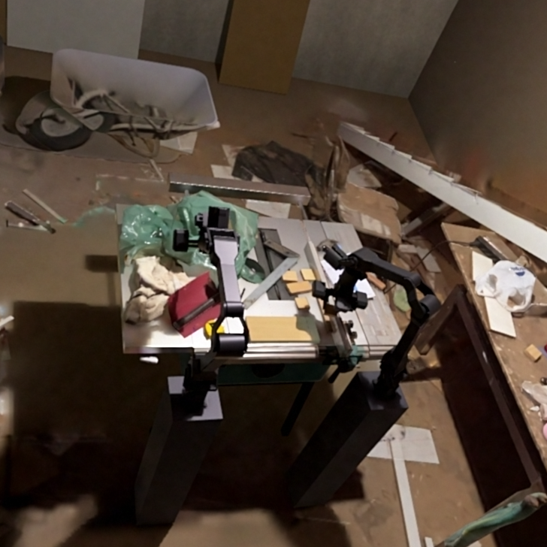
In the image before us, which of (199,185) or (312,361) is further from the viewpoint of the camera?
(199,185)

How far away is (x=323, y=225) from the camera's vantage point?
7.735ft

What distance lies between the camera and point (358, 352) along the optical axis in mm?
1950

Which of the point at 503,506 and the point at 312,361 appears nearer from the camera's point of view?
the point at 312,361

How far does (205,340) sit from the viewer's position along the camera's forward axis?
1.782 metres

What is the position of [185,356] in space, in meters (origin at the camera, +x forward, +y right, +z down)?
(1.998, -0.306, 0.287)

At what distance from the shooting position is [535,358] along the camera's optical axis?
219.2 centimetres

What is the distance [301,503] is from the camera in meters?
2.295

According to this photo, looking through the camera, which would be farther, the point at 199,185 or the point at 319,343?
the point at 199,185

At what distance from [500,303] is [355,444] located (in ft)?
2.894

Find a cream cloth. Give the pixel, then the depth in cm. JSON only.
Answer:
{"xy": [150, 298], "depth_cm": 177.0}

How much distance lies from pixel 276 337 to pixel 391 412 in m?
0.440

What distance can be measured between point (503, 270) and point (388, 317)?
0.645 m

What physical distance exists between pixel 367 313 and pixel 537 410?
688 mm

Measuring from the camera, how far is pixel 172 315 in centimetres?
177.8

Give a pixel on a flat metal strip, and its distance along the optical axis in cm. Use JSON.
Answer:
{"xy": [279, 249], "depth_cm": 214.0}

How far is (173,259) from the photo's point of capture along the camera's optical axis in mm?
1907

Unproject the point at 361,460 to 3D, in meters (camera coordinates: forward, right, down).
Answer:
(2.099, 0.318, 0.681)

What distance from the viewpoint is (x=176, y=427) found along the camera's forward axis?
159.8 centimetres
